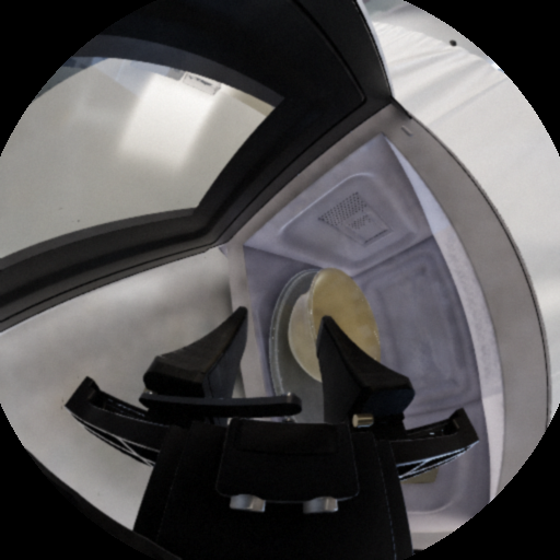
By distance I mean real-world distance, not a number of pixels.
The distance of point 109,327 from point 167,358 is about 141 mm.
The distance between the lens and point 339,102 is 85 mm.
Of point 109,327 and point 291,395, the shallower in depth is point 291,395.
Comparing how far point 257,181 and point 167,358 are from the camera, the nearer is point 167,358.
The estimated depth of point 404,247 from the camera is 305 mm.
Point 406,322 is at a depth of 315 mm.
